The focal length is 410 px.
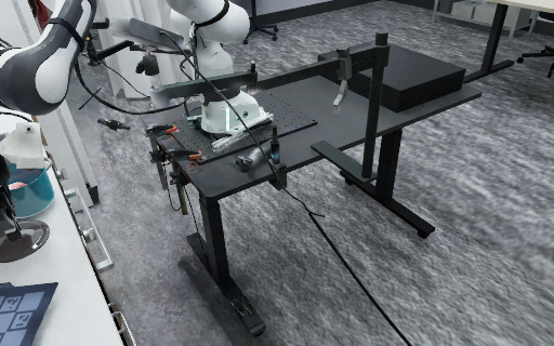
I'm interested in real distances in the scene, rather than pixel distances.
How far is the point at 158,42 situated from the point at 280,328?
1269 millimetres

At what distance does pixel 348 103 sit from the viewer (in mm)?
1578

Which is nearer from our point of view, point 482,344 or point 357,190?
point 482,344

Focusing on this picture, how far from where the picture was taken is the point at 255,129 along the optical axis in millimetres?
1390

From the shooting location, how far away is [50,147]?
201.1cm

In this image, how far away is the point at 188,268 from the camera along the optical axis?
190.4 centimetres

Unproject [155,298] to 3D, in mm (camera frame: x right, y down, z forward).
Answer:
(-523, 542, 1768)

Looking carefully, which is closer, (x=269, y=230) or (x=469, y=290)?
(x=469, y=290)

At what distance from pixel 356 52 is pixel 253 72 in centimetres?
25.2

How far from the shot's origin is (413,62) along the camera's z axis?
1668 millimetres

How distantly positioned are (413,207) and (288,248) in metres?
0.74

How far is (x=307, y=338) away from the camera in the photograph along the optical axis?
158.7 cm

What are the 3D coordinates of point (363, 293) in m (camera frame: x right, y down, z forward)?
(0.367, 0.514, 1.754)

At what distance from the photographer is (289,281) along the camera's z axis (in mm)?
1821

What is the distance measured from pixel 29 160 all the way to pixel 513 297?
5.955 ft

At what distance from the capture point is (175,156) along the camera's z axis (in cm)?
124.9

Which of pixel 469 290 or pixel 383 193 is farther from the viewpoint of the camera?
pixel 383 193

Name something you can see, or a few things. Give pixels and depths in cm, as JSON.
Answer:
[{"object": "dark grey cylinder", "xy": [250, 157], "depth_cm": 121.5}, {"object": "oven door handle", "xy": [103, 267], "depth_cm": 113.8}]
